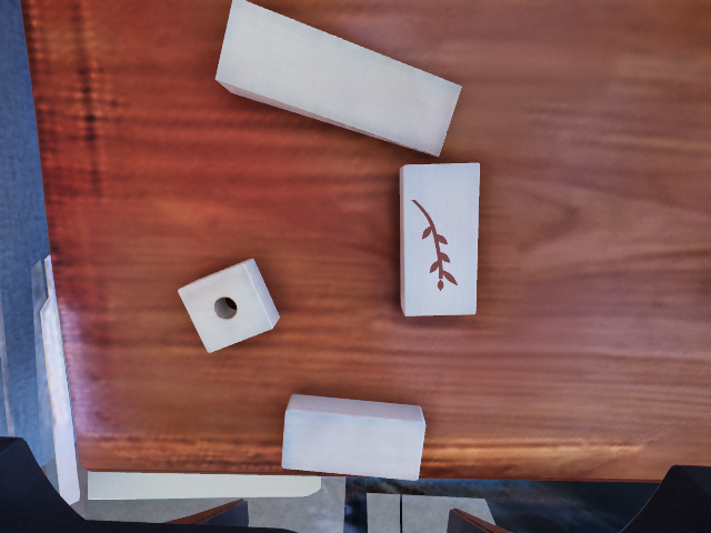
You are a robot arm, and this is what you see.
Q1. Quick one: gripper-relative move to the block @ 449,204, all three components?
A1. 39 mm to the right, then 106 mm up, then 46 mm forward

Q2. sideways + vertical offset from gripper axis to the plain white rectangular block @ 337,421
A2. 6 mm to the left, then 14 mm up

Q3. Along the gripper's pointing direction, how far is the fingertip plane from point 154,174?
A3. approximately 61 mm

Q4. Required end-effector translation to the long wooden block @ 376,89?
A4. 10 mm to the right, then 149 mm up, then 59 mm forward

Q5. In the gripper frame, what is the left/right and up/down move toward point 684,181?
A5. 141 mm to the right, then 114 mm up

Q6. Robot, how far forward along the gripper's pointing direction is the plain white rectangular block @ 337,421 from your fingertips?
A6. approximately 32 mm

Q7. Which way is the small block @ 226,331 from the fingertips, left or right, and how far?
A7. 52 mm to the left

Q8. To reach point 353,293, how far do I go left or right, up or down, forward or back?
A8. 1 mm to the right, then 65 mm up, then 55 mm forward

